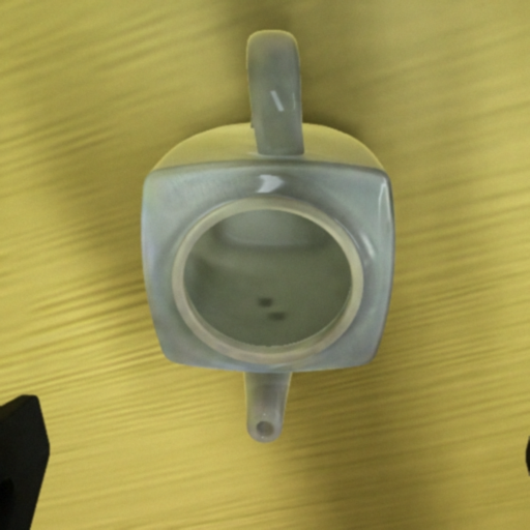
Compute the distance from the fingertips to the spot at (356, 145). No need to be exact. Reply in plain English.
Around 3 inches to the spot at (356, 145).
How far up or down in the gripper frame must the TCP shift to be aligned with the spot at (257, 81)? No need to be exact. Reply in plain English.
The gripper should go 2 inches up.
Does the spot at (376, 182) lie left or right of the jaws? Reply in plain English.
Right, no doubt.
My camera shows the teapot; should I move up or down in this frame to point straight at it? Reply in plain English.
Should be up.
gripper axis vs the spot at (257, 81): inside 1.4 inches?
no
